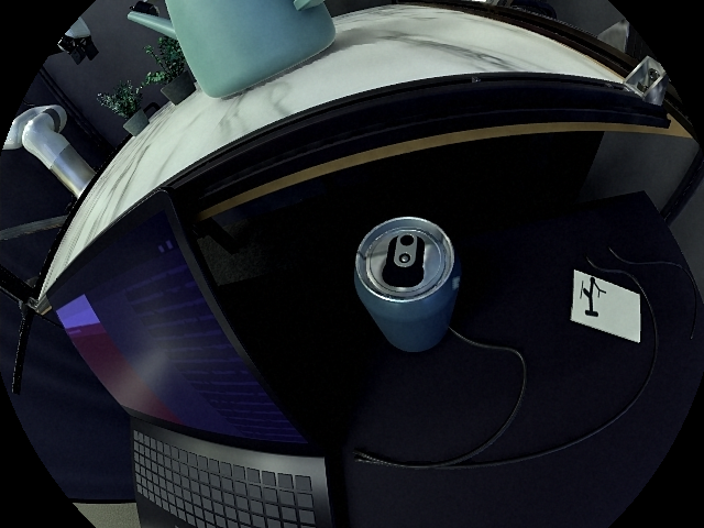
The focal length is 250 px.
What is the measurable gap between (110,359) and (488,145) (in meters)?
1.451

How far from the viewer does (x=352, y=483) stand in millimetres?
172

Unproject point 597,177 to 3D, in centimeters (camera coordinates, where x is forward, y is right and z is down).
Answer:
(48.8, 76.3, -26.8)

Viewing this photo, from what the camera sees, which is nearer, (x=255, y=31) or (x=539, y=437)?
(x=255, y=31)

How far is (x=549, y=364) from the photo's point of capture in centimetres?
17.4

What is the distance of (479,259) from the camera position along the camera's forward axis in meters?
0.248

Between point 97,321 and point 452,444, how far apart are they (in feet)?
1.120

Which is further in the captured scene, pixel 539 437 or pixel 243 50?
pixel 539 437

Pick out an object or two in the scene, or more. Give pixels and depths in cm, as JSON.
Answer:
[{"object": "green leafy plant", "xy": [178, 86], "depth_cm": 31.8}, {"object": "laptop", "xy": [198, 457], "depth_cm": 19.6}, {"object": "drink can", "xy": [415, 318], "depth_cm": 13.1}, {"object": "card", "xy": [602, 296], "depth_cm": 17.6}]

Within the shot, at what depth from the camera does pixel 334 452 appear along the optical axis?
19.2 cm

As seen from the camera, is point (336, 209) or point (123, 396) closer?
point (123, 396)

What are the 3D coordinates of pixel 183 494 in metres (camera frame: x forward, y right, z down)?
(0.171, -0.212, 0.290)

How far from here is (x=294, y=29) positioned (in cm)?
12.4

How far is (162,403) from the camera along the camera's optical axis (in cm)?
18.4

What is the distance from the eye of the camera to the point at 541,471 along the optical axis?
125mm

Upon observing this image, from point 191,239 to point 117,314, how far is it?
0.398ft

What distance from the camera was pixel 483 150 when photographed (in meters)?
1.067

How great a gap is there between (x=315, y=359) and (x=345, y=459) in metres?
0.107
